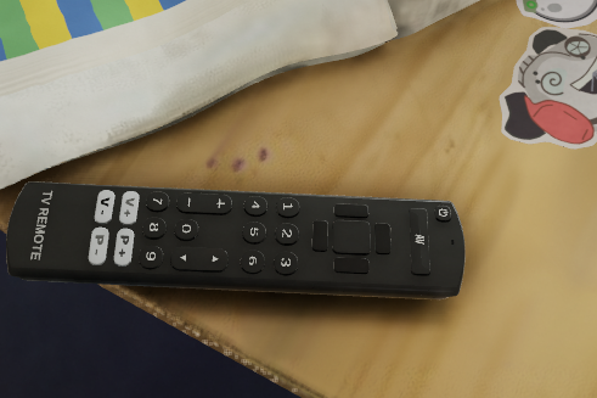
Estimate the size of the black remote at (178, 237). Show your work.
Real span: about 15.7 cm
Edge pixels: (7, 230), (465, 251)
Apparent span = sqrt((465 - 7)^2 + (251 - 230)^2) = 458 px
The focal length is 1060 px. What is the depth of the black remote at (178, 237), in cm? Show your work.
Distance from the camera = focal length * real span / apparent span = 1060 * 15.7 / 458 = 36.3 cm
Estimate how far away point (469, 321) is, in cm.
36.7
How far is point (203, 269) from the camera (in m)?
0.355
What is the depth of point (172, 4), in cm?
42.4
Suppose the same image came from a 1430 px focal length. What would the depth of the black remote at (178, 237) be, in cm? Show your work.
Distance from the camera = focal length * real span / apparent span = 1430 * 15.7 / 458 = 49.0 cm
